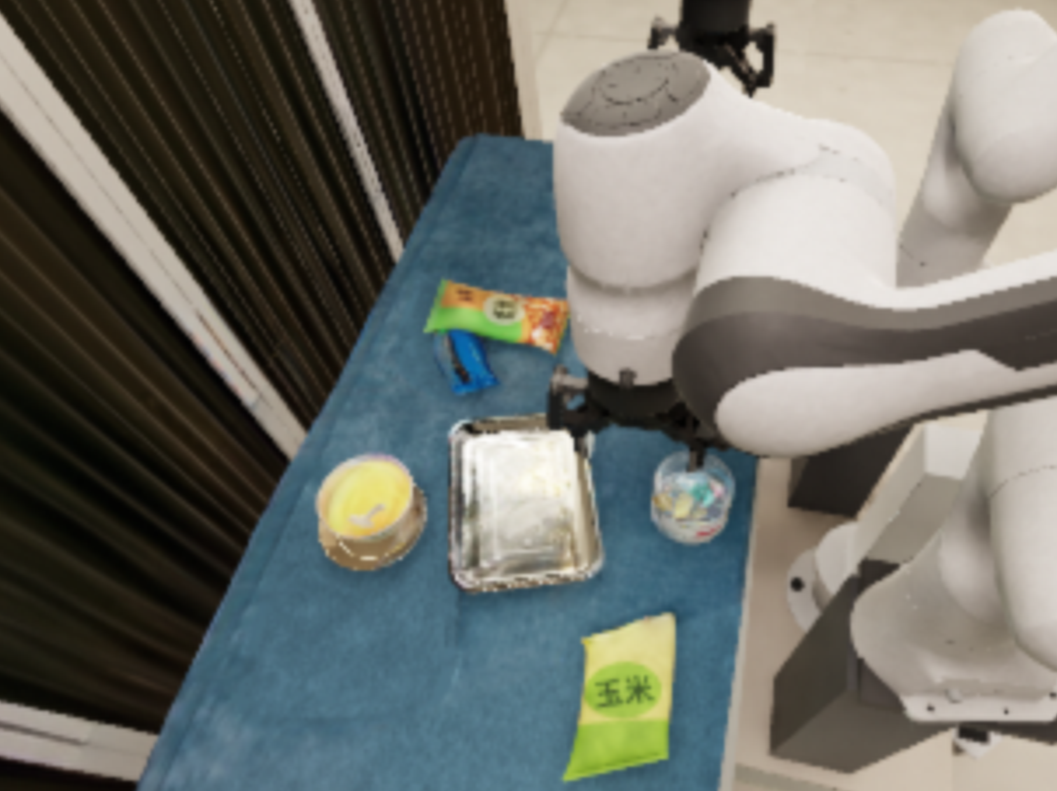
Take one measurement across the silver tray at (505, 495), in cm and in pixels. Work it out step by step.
True size ≈ 19.5 cm
Edge pixels: (448, 506), (594, 497)
Size in the image = √((594 − 448)² + (506 − 497)²) = 146 px
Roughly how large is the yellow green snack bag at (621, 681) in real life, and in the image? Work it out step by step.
True size ≈ 15.0 cm
Edge pixels: (615, 769), (625, 626)
Size in the image = √((625 − 615)² + (769 − 626)²) = 143 px
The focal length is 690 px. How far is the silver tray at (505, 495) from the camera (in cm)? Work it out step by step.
Distance from the camera = focal length × true size ÷ size in the image = 690 × 19.5 ÷ 146 = 92.2 cm
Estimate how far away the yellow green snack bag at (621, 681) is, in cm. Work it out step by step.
Distance from the camera = focal length × true size ÷ size in the image = 690 × 15.0 ÷ 143 = 72.4 cm
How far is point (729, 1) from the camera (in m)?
0.704
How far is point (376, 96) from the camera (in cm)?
133.6
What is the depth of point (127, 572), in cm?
92.9
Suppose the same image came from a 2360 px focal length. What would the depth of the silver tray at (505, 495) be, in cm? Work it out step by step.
Distance from the camera = focal length × true size ÷ size in the image = 2360 × 19.5 ÷ 146 = 315.2 cm
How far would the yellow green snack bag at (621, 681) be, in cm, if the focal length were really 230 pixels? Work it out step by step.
Distance from the camera = focal length × true size ÷ size in the image = 230 × 15.0 ÷ 143 = 24.1 cm
